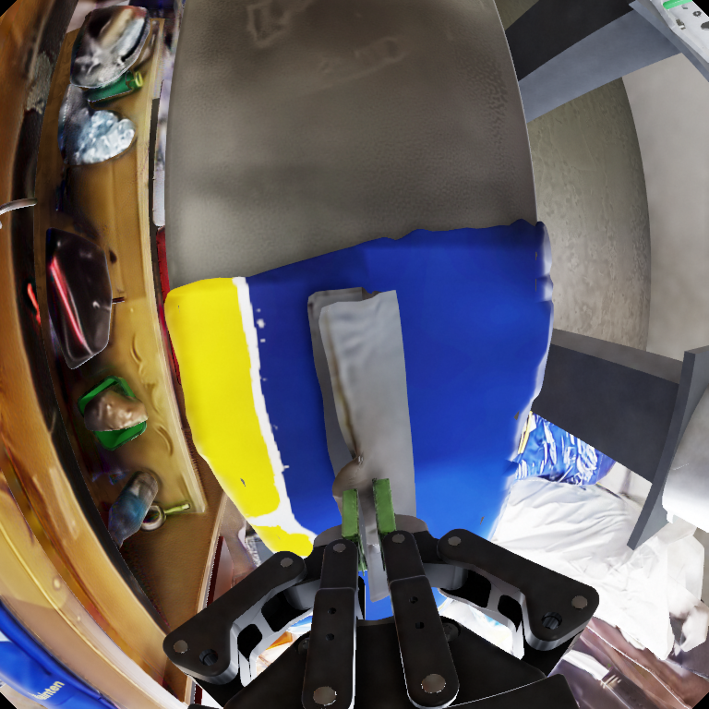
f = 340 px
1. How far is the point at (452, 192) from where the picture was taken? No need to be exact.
23cm
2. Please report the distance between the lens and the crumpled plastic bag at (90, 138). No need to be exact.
38cm
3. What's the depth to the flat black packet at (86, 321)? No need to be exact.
38cm
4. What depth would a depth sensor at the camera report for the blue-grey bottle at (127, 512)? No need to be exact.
43cm
